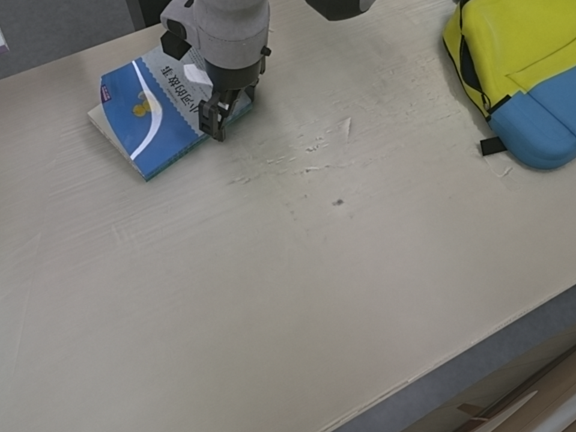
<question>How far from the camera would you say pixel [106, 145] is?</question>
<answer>25.9 in</answer>
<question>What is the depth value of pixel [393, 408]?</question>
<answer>49.6 in</answer>
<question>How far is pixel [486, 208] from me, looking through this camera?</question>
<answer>26.7 in</answer>
